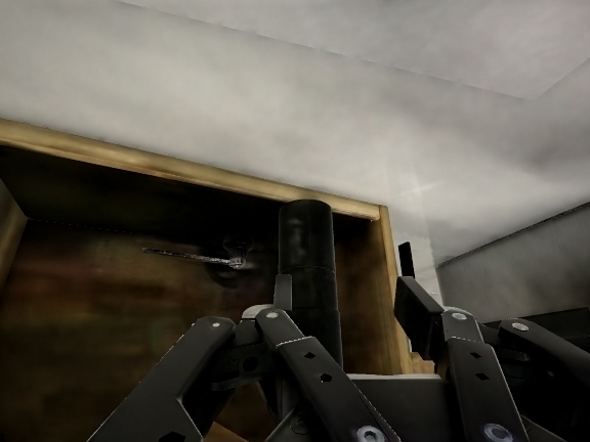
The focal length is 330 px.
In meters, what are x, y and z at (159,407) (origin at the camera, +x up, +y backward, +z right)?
(-0.042, -0.074, -0.031)

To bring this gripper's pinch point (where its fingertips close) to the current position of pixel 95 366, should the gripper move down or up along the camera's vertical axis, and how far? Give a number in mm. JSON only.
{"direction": "down", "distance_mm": 65}

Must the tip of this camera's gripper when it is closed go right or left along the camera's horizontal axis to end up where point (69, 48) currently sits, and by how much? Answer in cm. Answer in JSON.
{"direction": "left", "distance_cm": 11.1}

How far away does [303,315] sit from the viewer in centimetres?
18.4

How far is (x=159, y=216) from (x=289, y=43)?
16.2cm

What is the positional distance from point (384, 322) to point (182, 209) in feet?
0.525

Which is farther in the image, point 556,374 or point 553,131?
point 553,131

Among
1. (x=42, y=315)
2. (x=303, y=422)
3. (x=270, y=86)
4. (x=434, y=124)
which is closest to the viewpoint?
(x=303, y=422)

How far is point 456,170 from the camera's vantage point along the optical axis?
0.209 metres

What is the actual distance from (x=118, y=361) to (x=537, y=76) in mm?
296

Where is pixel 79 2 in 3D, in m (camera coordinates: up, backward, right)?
(0.074, -0.111, -0.073)

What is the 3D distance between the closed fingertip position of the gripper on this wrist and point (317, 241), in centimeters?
4.5

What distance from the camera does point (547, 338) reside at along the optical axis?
0.344ft

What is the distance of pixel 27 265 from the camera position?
231mm

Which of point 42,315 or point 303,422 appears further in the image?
point 42,315

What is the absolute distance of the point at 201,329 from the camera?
0.342 feet

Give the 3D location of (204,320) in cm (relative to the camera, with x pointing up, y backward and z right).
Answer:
(-3.4, -11.0, -3.1)

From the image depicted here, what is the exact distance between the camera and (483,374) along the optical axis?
0.264 ft

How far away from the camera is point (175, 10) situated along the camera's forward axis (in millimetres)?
112

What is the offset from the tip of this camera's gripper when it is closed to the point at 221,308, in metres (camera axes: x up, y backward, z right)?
(-0.039, -0.111, -0.086)

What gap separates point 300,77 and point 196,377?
12.0cm

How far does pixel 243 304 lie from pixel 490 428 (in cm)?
23.8

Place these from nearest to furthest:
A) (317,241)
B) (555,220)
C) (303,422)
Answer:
(303,422)
(317,241)
(555,220)

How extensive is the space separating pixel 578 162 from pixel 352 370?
0.205m

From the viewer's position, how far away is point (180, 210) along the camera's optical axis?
0.229 meters

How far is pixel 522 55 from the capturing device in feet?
0.424

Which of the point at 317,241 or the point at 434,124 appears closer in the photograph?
the point at 434,124
